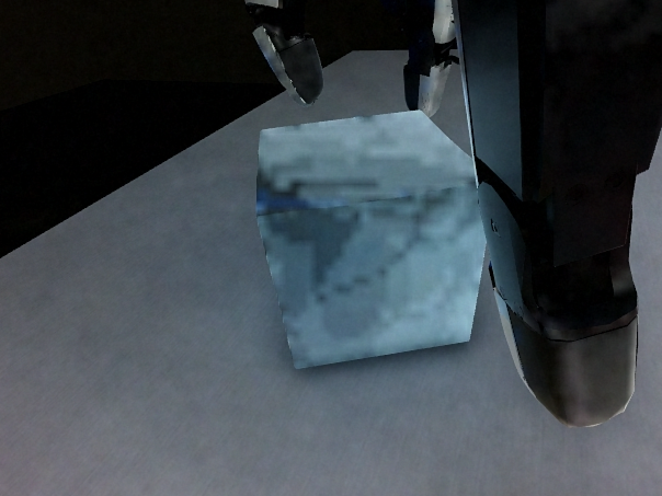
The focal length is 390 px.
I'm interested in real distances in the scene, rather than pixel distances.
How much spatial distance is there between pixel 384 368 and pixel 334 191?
2.41 inches

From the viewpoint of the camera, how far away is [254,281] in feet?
0.55

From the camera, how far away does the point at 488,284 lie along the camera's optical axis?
153 millimetres

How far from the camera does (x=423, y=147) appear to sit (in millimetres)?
116

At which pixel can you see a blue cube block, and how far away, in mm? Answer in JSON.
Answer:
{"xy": [386, 256], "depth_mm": 105}

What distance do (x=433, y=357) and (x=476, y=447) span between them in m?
0.03

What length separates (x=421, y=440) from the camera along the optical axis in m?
0.11

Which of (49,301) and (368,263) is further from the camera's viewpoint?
(49,301)

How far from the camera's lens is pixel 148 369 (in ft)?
0.44

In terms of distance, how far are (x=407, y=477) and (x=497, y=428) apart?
0.03m

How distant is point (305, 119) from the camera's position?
336mm

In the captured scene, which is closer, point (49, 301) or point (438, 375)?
point (438, 375)

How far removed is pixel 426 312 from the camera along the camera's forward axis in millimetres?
120

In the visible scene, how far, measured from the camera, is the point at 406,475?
0.10m

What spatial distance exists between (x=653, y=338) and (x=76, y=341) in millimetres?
201

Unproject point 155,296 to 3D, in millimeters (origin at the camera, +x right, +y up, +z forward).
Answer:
(-74, -20, 165)

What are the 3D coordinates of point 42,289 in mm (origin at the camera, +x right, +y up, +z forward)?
(-130, -19, 176)

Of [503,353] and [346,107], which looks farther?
[346,107]
